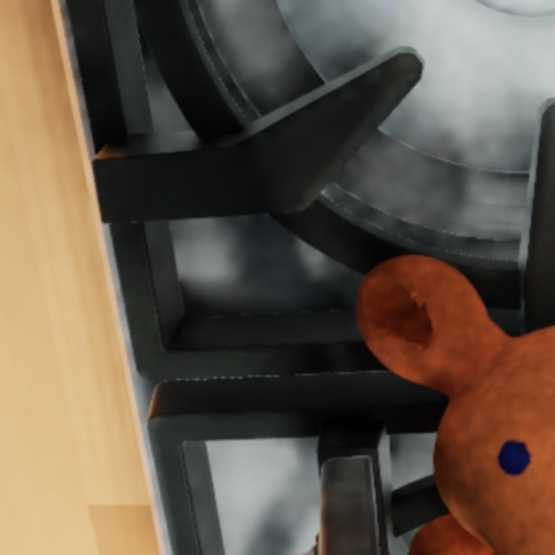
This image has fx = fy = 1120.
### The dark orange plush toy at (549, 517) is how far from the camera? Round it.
13 centimeters

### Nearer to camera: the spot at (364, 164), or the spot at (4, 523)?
The spot at (364, 164)

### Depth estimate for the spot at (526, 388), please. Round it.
14 centimeters

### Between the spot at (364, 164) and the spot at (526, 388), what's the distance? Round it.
5 centimeters

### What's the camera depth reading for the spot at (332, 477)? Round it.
15 centimeters

